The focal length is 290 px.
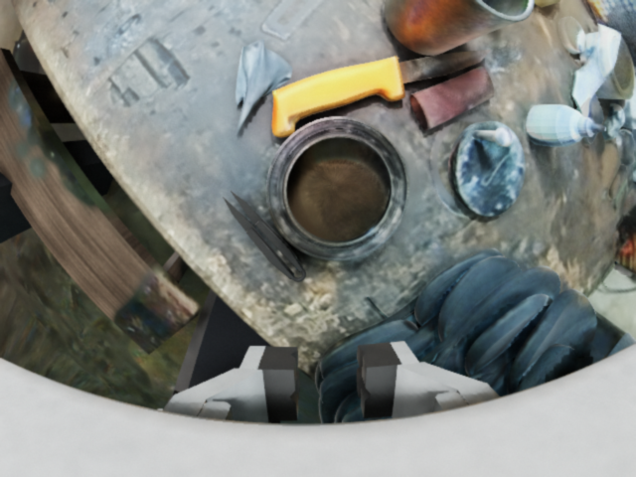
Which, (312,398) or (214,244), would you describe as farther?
(312,398)

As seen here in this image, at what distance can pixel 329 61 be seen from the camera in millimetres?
219

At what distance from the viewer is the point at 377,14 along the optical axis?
208 mm

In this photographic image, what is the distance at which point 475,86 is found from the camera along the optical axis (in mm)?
223

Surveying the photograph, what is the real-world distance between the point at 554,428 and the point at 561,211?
1.360 ft

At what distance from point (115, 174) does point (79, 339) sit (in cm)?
130.9

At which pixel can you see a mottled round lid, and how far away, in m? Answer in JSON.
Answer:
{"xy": [481, 184], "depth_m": 0.256}

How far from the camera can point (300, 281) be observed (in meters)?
0.282

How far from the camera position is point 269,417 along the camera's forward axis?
71 mm

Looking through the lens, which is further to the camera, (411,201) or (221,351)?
(221,351)

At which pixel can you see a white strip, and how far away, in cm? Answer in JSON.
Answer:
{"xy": [591, 69], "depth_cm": 22.0}

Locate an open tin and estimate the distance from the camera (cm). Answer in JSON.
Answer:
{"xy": [321, 179], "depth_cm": 24.5}

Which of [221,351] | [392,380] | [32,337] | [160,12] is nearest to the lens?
[392,380]

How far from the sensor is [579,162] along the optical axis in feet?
0.938

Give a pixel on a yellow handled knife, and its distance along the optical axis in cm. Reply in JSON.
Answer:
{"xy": [319, 96], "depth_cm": 21.3}

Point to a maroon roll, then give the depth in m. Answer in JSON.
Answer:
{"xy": [461, 95], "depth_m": 0.225}

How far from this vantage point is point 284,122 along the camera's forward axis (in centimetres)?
21.7

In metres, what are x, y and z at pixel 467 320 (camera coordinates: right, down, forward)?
(0.125, 0.068, 0.217)

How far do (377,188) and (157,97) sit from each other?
0.211 m

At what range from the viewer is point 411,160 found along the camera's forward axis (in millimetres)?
257

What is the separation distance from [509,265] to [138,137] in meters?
0.344

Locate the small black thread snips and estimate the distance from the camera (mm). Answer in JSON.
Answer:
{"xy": [266, 251], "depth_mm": 258}

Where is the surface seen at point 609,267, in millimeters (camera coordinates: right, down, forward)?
(567, 57, 369)
